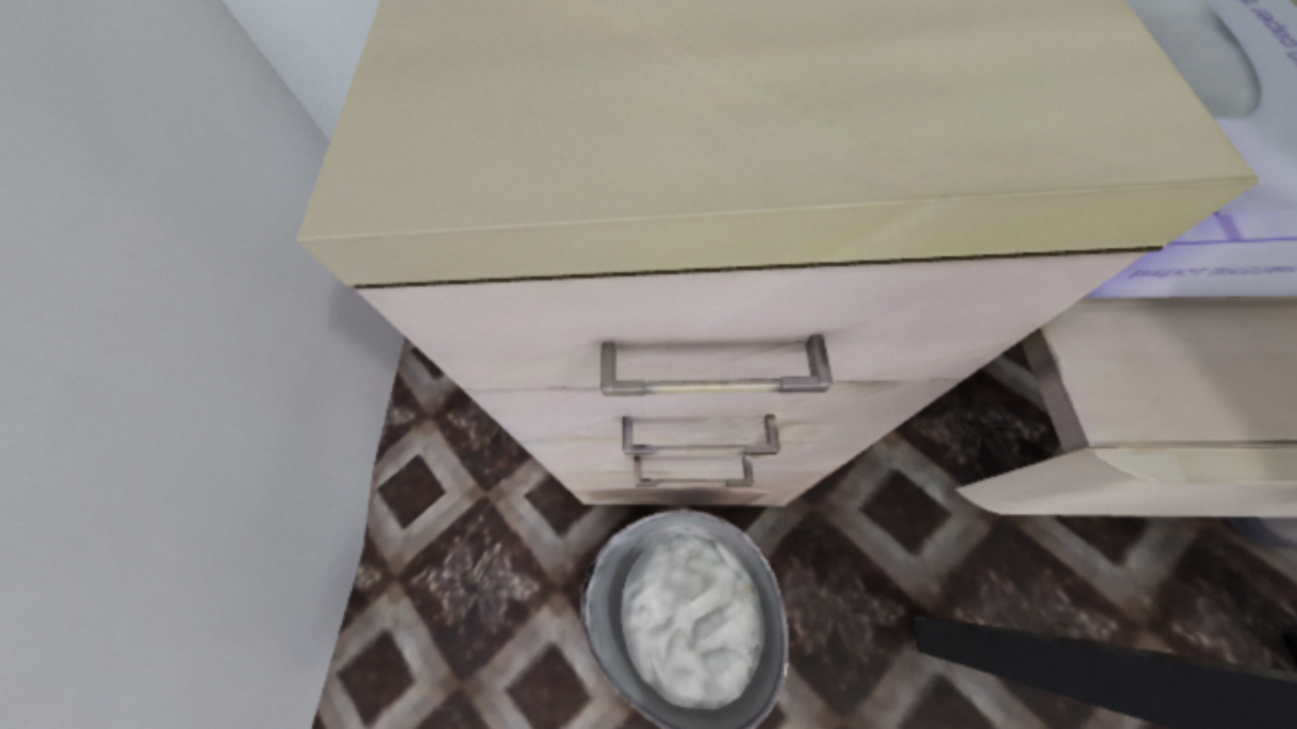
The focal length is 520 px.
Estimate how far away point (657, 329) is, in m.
0.251
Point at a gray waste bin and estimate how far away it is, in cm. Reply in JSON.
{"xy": [697, 615], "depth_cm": 62.4}
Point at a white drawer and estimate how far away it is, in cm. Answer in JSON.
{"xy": [527, 343], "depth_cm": 27.0}
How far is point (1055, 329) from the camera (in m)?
0.242
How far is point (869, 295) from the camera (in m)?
0.217
